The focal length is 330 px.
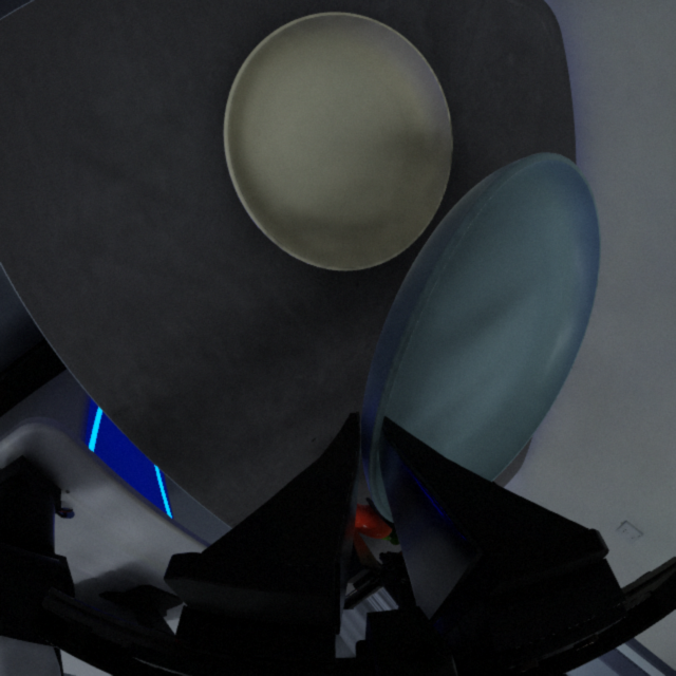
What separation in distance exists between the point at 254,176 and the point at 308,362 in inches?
6.90

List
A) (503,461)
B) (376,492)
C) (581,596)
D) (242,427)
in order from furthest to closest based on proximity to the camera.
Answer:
1. (242,427)
2. (503,461)
3. (376,492)
4. (581,596)

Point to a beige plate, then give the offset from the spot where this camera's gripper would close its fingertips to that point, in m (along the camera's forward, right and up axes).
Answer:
[370,137], offset (0.111, 0.014, 0.189)

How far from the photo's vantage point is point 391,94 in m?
0.220

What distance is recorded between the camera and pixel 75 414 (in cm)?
49.5

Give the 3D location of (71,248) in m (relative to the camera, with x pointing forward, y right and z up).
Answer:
(0.164, -0.176, 0.059)

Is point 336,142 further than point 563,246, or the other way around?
point 336,142

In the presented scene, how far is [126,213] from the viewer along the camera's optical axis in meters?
0.177

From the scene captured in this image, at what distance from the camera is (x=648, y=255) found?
39.8 centimetres

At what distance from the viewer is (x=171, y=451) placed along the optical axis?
0.269m

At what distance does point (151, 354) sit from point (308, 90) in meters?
0.226

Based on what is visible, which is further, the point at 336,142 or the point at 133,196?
the point at 336,142

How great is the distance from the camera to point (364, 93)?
208 mm

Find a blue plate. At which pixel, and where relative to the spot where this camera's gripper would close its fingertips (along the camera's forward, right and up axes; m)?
[500,300], offset (0.033, 0.069, 0.049)

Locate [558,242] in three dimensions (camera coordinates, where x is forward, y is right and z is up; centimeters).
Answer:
(16.2, 13.1, 5.7)

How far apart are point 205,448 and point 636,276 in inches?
29.15

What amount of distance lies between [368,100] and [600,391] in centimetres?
80.9

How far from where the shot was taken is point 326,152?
0.216m

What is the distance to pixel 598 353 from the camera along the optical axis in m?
0.597
